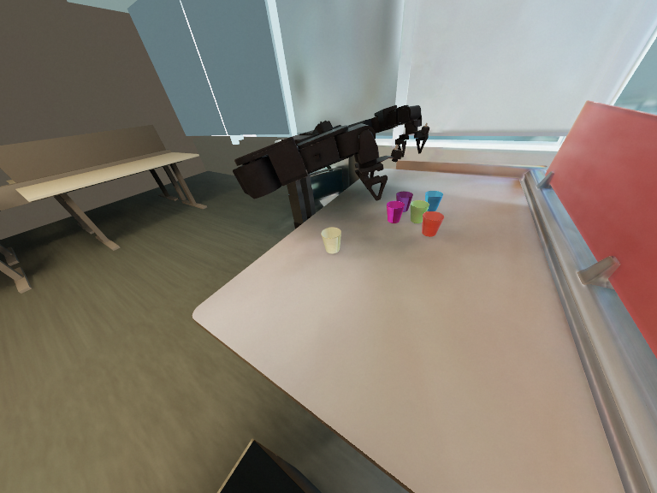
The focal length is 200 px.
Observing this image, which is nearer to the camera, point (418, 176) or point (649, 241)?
point (649, 241)

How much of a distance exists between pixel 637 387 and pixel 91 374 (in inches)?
87.63

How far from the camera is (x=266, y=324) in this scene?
1.799ft

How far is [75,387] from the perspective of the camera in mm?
1166

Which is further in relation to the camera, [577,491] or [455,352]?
[455,352]

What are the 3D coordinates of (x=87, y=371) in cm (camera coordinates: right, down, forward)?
(-149.2, 77.6, 123.2)

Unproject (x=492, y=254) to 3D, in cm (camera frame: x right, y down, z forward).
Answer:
(56.7, 2.8, 68.9)

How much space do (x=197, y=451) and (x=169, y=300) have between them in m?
1.134

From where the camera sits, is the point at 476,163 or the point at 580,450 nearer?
the point at 580,450

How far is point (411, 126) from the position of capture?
932 mm

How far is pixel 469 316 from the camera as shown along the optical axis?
1.693ft

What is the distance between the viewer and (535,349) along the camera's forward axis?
0.440 m

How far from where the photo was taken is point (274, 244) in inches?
84.94

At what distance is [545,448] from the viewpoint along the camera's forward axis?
324mm

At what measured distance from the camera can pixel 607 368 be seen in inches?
14.87

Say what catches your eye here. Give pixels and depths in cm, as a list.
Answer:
- red plastic cup (427,226): 76.9 cm
- cream plastic cup (334,235): 77.9 cm

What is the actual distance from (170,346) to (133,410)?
0.338 meters

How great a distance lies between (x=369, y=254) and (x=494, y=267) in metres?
0.394
